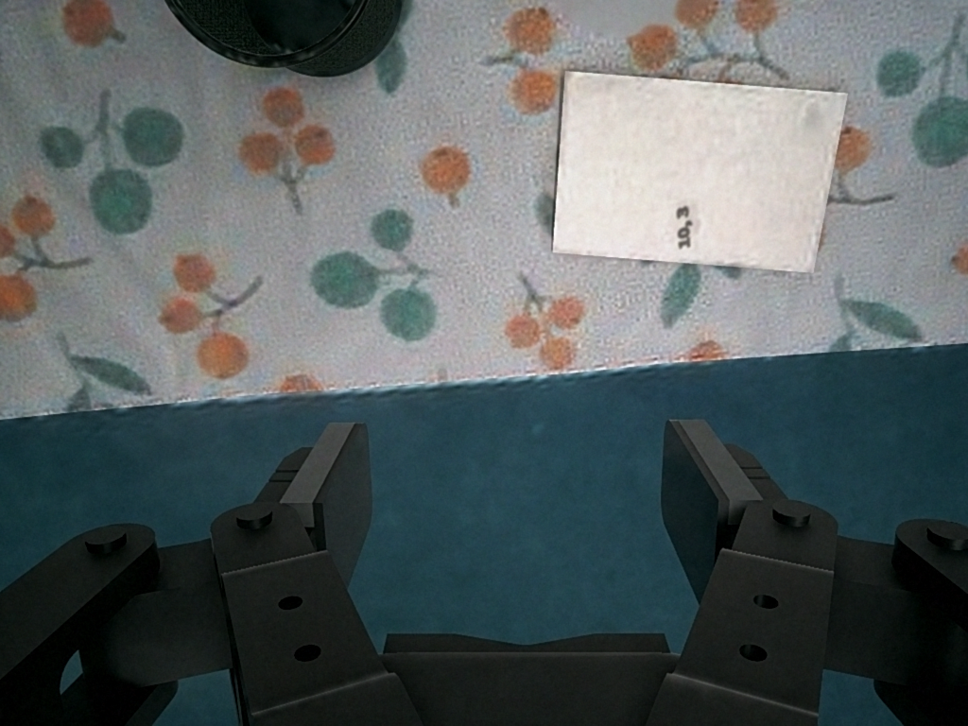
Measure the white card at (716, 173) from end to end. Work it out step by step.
Physical span ≈ 14.2 cm
Edges: (558, 161), (830, 183)
Span in the image = √((830 − 558)² + (183 − 161)²) = 273 px
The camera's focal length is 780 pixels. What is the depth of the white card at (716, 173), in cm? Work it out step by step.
Distance = focal length × physical span ÷ span in the image = 780 × 14.2 ÷ 273 = 40.6 cm
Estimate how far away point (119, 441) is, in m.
0.461
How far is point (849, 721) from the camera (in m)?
0.505
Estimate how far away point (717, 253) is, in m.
0.416
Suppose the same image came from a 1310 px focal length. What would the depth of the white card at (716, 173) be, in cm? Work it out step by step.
Distance = focal length × physical span ÷ span in the image = 1310 × 14.2 ÷ 273 = 68.1 cm
